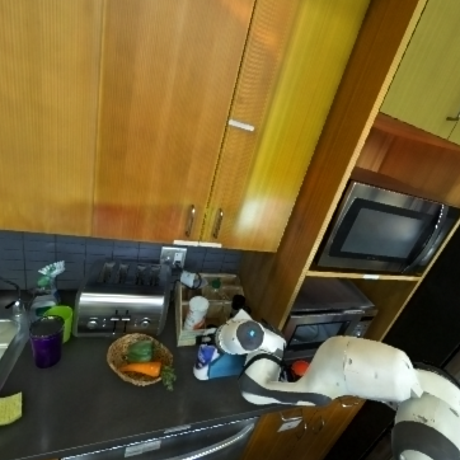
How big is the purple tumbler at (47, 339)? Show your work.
True size: about 16.9 cm
Edges: (47, 315), (47, 368)
Apparent size = 368 - 315 = 53 px
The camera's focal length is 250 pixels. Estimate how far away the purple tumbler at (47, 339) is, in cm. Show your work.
Distance = focal length * true size / apparent size = 250 * 16.9 / 53 = 79.7 cm
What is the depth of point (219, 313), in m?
1.194
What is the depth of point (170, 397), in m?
0.853
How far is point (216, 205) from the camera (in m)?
0.817
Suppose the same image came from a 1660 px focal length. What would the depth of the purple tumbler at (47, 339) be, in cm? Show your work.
Distance = focal length * true size / apparent size = 1660 * 16.9 / 53 = 529.3 cm
